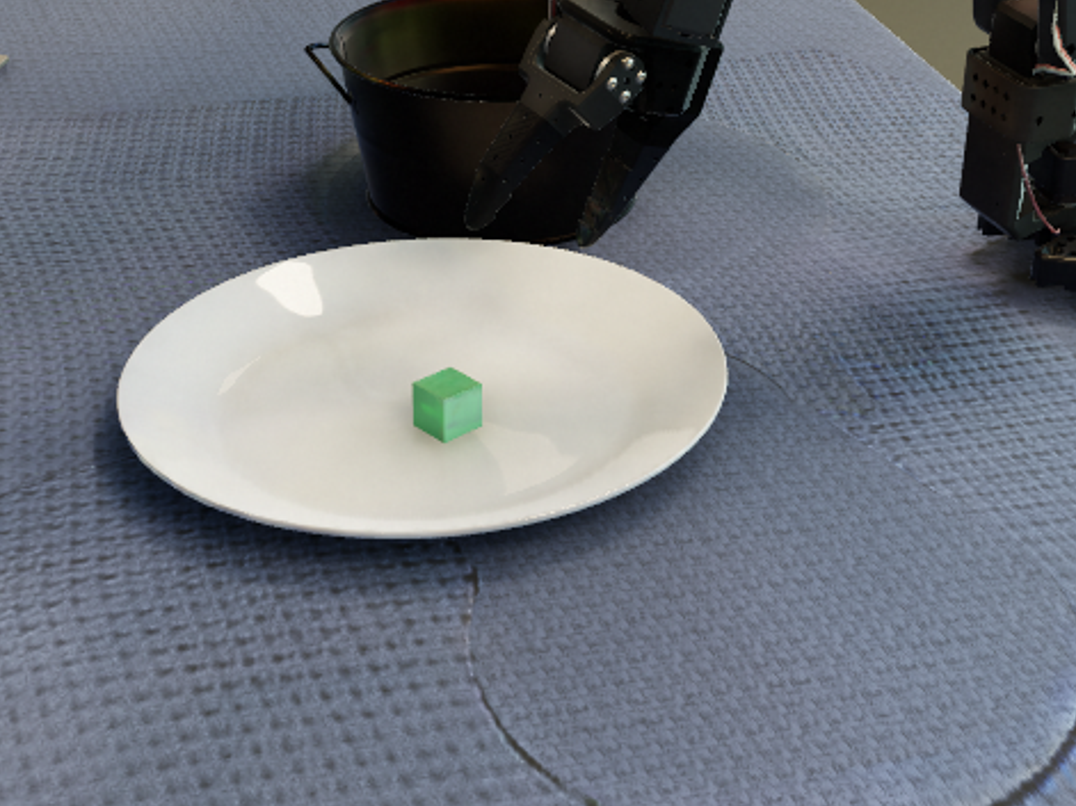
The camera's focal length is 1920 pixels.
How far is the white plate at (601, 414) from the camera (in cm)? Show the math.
Actual size ≈ 24.4 cm
Edge pixels: (116, 388), (726, 388)
Apparent size = 726 − 116 = 610 px
Distance = focal length × actual size / apparent size = 1920 × 24.4 / 610 = 76.8 cm
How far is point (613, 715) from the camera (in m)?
0.627
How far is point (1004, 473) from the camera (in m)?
0.778
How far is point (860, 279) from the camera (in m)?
0.933
